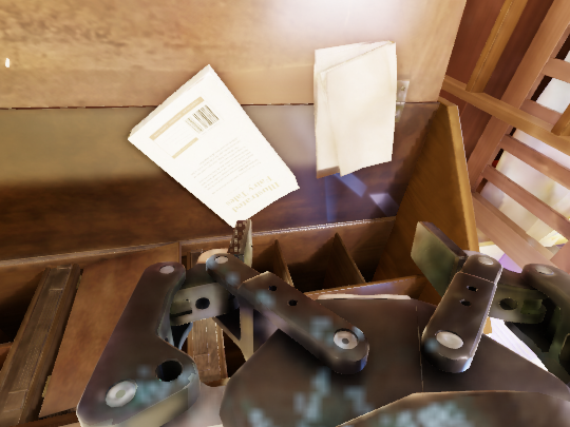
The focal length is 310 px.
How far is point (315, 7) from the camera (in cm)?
35.5
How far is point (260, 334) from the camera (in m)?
0.100
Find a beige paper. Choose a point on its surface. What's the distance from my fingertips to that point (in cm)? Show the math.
Where the fingertips would meet: pixel (330, 227), depth ≈ 17.3 cm
Beige paper: pixel (361, 72), depth ≈ 39.1 cm
Forward = object depth - fingertip depth = 39.1 - 17.3 = 21.8 cm
Right of the fingertips ≈ 7.1 cm
Down from the fingertips ≈ -19.9 cm
Total distance = √(forward² + right² + down²) = √(21.8² + 7.1² + (-19.9)²) = 30.4 cm
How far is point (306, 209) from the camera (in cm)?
53.6
